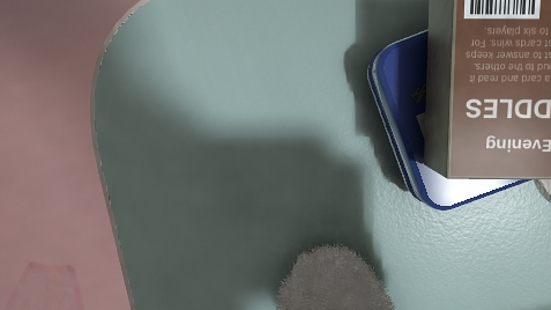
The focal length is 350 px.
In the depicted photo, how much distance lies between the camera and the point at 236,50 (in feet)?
0.476

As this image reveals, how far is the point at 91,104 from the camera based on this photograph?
157 mm

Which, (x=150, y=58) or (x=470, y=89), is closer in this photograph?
(x=470, y=89)

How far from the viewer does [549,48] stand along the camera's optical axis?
0.082 m

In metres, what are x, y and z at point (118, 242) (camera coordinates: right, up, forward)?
(-0.065, -0.037, 0.163)

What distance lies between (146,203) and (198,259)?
0.033 m

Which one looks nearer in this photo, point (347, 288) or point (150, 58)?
point (347, 288)

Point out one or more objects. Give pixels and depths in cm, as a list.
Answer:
- blue tin case [391, 133]: 12.8 cm
- brown card deck box [520, 64]: 8.4 cm
- grey pom pom [339, 303]: 11.5 cm

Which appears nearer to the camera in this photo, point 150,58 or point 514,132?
point 514,132

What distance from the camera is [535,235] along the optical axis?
0.136 metres

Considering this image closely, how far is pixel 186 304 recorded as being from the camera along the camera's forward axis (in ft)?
0.534

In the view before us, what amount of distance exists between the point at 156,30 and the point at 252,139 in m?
0.058

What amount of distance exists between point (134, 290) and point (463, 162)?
0.146 metres

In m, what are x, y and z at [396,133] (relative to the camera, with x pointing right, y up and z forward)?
(0.043, 0.008, 0.117)

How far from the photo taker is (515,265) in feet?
0.457

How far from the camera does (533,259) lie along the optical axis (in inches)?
5.43

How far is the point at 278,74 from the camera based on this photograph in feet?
0.472

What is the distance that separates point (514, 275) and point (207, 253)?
13.3 centimetres
